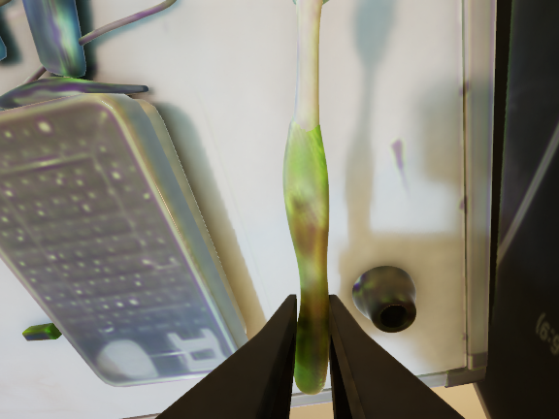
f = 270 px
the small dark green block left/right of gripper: left
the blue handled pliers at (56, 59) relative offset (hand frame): 107 millimeters to the left, 95 millimeters up, 40 millimeters forward
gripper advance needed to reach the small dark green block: 43 millimeters
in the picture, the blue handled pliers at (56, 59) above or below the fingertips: above
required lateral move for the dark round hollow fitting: right
